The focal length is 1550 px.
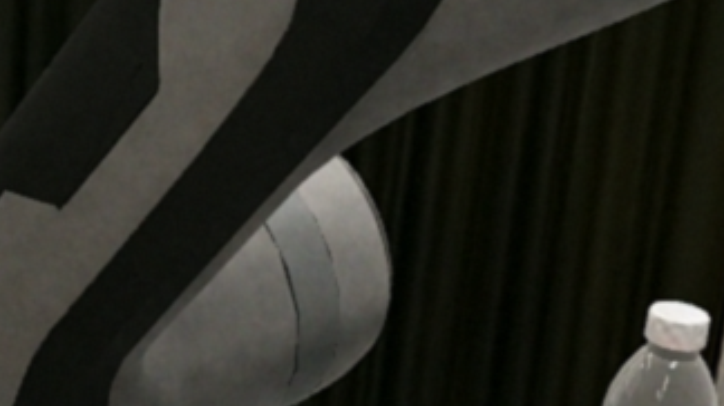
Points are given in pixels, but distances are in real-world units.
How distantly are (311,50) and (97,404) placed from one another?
0.125 meters

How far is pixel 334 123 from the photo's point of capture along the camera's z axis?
34.1 centimetres

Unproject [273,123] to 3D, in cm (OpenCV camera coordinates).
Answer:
(-1.9, -1.7, 33.6)

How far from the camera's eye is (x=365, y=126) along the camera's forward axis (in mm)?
349

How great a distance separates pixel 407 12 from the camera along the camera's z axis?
12.63 inches

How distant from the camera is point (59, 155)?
37.0 centimetres

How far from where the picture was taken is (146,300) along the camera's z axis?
369 millimetres

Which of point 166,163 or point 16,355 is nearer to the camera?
point 166,163

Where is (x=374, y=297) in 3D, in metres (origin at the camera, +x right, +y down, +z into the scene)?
(0.004, 0.030, 0.495)

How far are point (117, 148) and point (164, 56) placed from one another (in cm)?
2.6

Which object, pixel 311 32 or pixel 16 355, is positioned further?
pixel 16 355

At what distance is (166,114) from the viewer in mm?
349

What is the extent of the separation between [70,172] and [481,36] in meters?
0.104

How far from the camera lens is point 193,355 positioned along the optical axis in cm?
43.6

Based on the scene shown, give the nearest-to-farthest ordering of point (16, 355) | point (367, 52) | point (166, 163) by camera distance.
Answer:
point (367, 52) < point (166, 163) < point (16, 355)

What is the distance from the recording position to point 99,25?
35.9cm

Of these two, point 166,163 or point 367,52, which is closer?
point 367,52

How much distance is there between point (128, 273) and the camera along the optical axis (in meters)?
0.367

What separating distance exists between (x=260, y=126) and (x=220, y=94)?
0.039 feet

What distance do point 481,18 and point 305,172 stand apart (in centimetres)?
5.7

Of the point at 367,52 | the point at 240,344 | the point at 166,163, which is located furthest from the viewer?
the point at 240,344

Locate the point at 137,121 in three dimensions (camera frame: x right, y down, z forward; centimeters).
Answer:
(-5.1, -1.9, 35.4)

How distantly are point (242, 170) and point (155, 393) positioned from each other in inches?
4.07
